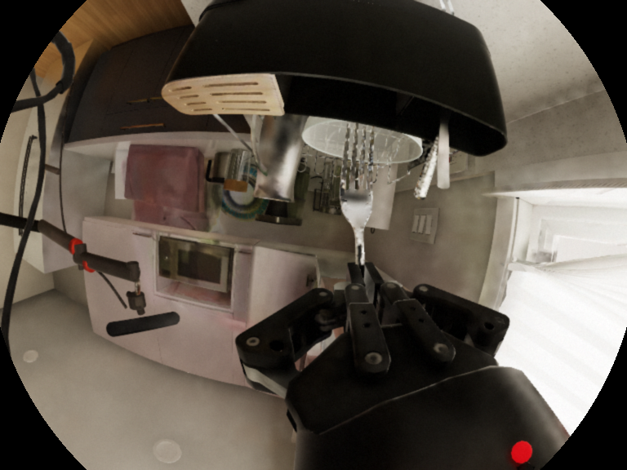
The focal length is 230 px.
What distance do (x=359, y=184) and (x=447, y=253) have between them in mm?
550

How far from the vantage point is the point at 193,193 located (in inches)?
39.36

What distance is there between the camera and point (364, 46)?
11.5 centimetres

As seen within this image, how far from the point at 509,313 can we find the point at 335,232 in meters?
1.286

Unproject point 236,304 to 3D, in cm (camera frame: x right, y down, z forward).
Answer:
(-45.7, 41.4, 123.8)

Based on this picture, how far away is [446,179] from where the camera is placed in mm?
172

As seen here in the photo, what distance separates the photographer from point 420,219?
0.743m

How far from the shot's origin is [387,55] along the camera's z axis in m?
0.114

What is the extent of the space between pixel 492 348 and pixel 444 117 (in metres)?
0.178

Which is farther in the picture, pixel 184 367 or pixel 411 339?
pixel 184 367

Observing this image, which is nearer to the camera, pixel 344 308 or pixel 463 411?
pixel 463 411

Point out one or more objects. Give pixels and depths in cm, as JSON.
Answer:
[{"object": "glass jar", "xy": [238, 165], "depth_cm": 97.6}, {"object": "dusty pink box", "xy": [166, 166], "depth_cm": 95.0}, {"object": "fork", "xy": [355, 201], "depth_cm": 16.3}, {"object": "utensil holder", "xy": [420, 57], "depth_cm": 11.3}]

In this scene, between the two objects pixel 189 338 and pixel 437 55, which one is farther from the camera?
pixel 189 338

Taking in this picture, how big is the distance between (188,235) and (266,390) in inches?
52.89

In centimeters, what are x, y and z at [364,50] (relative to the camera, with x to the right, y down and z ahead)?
(3.5, -12.6, 11.5)

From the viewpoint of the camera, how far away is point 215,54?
0.119 metres

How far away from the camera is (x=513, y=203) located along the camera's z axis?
0.331m

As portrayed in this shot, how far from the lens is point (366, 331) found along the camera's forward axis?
0.077 metres
